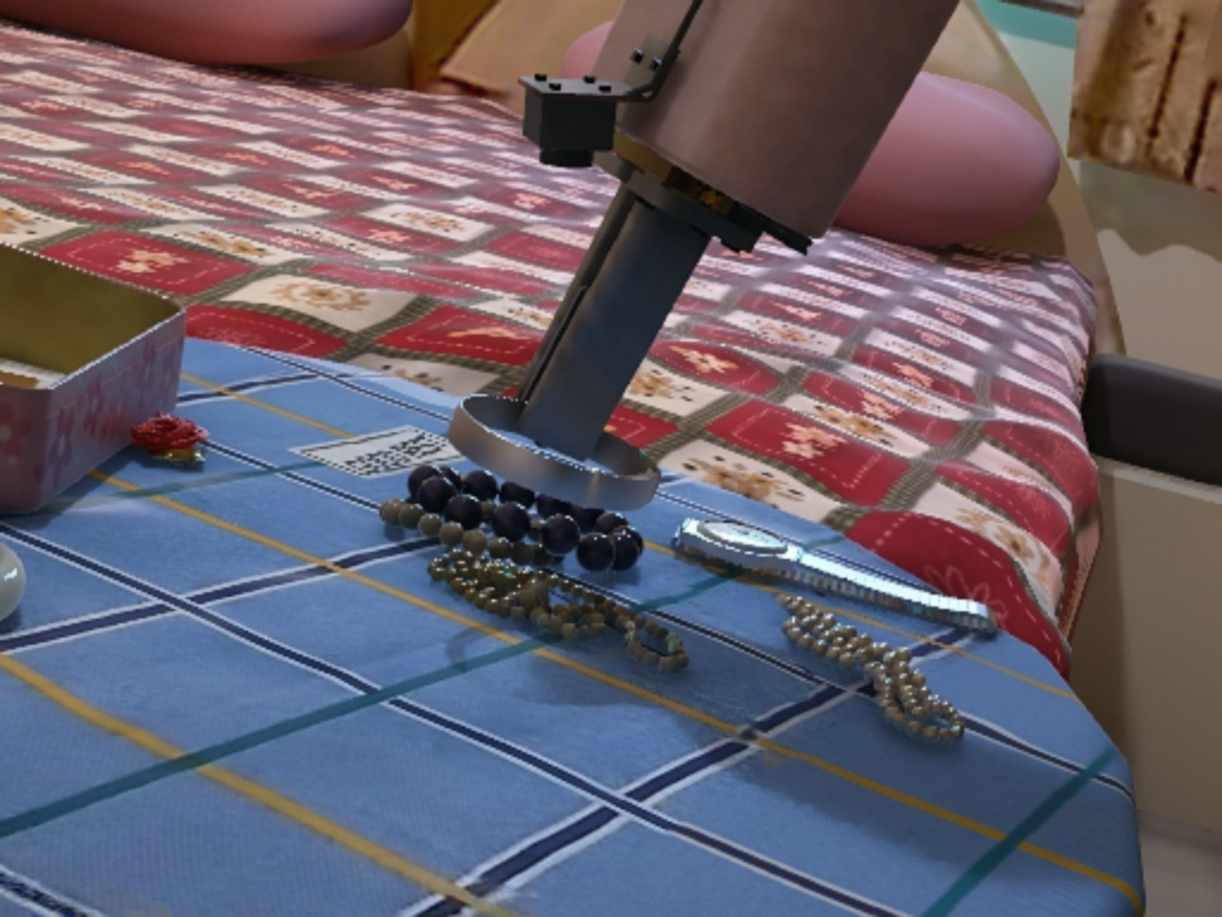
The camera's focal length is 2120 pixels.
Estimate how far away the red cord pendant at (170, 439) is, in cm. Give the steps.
True size ≈ 2.3 cm
Edge pixels: (131, 427), (193, 446)
Size in the image = √((193 - 131)² + (446 - 427)²) = 65 px
Distance = focal length · true size / size in the image = 2120 · 2.3 / 65 = 75.0 cm
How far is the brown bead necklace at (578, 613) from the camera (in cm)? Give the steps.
True size ≈ 9.1 cm
Edge pixels: (428, 563), (684, 649)
Size in the image = √((684 - 428)² + (649 - 563)²) = 270 px
Distance = focal length · true size / size in the image = 2120 · 9.1 / 270 = 71.5 cm
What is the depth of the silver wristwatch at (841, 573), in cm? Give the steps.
True size ≈ 12.4 cm
Edge pixels: (678, 530), (994, 615)
Size in the image = √((994 - 678)² + (615 - 530)²) = 327 px
Distance = focal length · true size / size in the image = 2120 · 12.4 / 327 = 80.4 cm
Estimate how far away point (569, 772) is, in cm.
56.3
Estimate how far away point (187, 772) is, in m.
0.505
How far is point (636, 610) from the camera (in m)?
0.731
